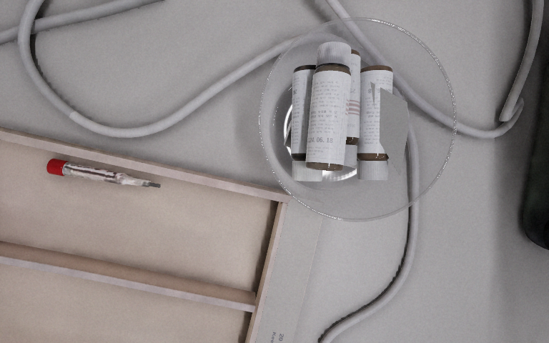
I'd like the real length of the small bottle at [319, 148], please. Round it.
Roughly 6 cm.
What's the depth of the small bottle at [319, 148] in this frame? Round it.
Roughly 19 cm.
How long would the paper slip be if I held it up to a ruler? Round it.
Roughly 5 cm.
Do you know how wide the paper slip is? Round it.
Roughly 2 cm.
